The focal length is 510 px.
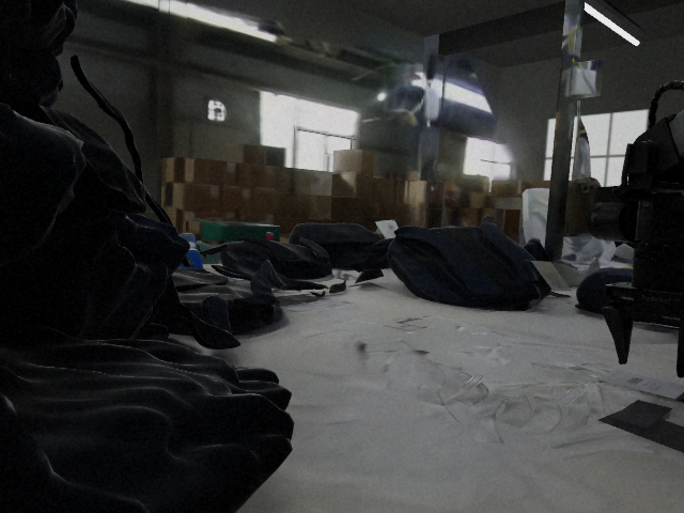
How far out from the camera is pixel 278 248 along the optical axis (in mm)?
1604

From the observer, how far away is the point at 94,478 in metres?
0.186

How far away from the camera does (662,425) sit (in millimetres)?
580

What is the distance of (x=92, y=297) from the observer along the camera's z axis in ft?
1.454

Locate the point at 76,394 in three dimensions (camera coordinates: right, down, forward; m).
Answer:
(-0.141, 0.073, 0.273)

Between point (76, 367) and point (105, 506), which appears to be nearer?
point (105, 506)

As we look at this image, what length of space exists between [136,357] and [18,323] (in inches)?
4.00

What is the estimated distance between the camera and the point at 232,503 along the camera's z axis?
0.725 ft

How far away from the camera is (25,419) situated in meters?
0.223

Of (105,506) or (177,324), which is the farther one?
(177,324)

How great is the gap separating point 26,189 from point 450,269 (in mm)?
1190

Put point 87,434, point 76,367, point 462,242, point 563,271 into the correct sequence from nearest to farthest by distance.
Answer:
point 87,434
point 76,367
point 462,242
point 563,271

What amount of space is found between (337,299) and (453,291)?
0.291 m

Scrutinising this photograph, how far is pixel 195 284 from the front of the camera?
41.21 inches

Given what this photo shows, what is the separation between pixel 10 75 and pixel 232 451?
33.7cm

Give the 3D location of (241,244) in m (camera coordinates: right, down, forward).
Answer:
(-0.343, -0.042, 1.744)

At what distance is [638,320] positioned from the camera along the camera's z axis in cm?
111.5
